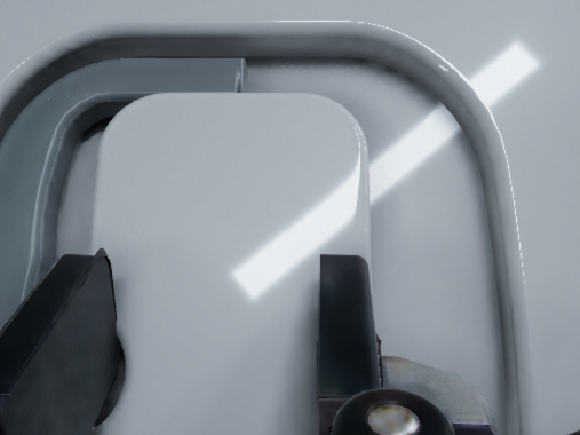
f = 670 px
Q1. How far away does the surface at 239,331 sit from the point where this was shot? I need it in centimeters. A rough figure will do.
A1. 11 centimeters.

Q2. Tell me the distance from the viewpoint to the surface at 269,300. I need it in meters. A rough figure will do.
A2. 0.11 meters.

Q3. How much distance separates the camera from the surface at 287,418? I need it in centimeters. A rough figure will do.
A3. 11 centimeters.

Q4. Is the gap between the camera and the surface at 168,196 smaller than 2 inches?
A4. No.

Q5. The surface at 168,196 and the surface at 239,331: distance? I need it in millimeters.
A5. 26 millimeters.

